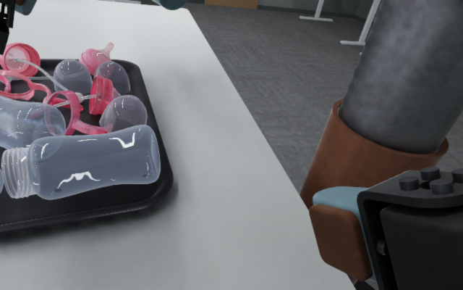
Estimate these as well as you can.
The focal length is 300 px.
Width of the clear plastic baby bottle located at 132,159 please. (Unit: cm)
I'd estimate 5.9 cm.
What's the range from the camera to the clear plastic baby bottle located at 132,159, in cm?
31.5 cm from the camera.
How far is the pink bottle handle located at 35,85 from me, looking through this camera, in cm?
It's 45.2 cm away.
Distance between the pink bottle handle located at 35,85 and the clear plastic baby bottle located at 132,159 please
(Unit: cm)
Estimated: 25.7 cm.
